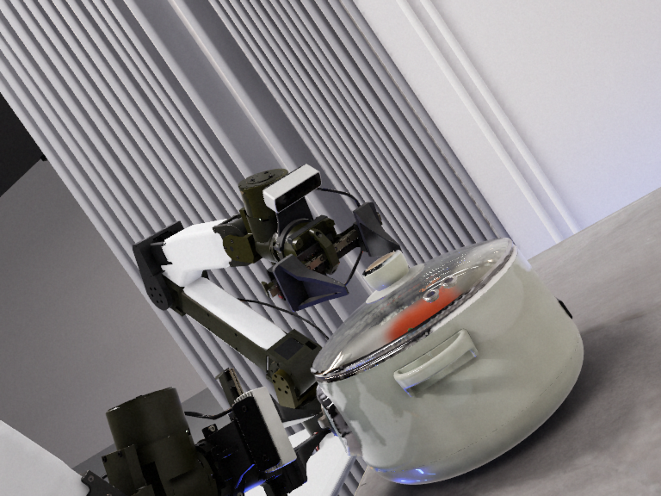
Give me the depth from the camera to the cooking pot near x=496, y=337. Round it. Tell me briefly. 0.5 m, roughly.
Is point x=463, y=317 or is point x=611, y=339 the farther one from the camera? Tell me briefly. Point x=611, y=339, it's more distant.
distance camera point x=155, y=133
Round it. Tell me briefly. The depth is 2.0 m.
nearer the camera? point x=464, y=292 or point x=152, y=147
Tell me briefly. Point x=464, y=292 is in front.
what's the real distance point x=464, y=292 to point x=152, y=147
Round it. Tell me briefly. Straight line: 1.7 m.
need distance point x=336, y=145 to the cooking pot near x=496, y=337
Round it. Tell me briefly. It comes to 1.4 m.
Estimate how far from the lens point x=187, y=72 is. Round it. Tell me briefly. 2.0 m or so.
